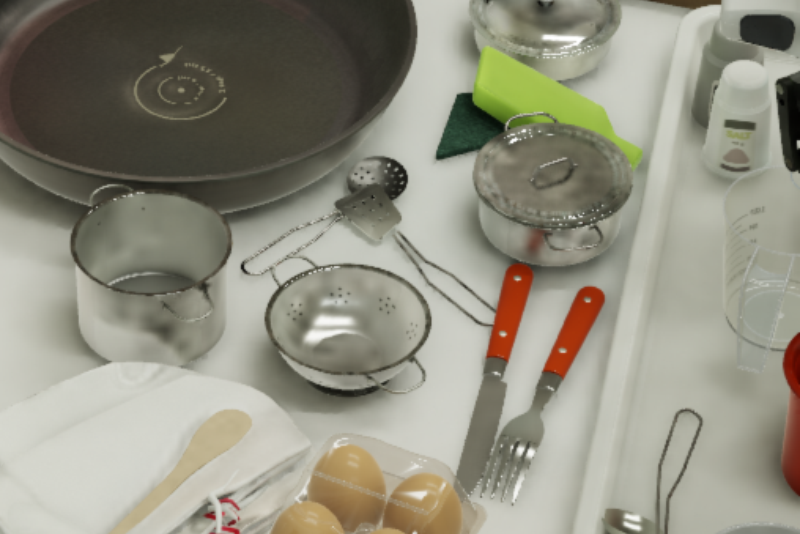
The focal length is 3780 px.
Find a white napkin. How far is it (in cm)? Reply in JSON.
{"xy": [106, 454], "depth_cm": 218.0}
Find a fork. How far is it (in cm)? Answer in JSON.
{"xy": [581, 303], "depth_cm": 229.9}
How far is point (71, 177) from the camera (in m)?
2.340
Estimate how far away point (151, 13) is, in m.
2.532
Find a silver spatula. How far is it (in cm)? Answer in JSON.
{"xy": [339, 205], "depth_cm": 237.7}
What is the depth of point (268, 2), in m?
2.540
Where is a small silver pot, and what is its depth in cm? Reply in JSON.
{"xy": [156, 300], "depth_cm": 223.5}
